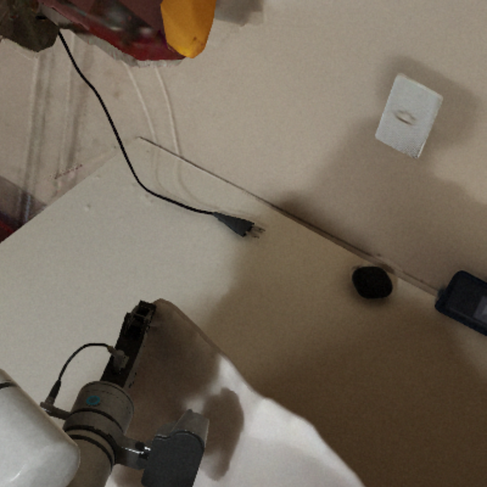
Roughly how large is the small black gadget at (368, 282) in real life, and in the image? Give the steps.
True size ≈ 5.5 cm
Edge pixels: (353, 282), (391, 282)
Apparent size = 391 - 353 = 38 px
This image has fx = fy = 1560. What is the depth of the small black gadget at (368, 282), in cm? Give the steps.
Depth = focal length × true size / apparent size = 1560 × 5.5 / 38 = 225.8 cm
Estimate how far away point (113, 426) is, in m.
1.430
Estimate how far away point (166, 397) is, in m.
1.621
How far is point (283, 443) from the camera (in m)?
1.507
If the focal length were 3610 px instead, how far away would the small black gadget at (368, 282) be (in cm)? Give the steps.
Depth = focal length × true size / apparent size = 3610 × 5.5 / 38 = 522.5 cm
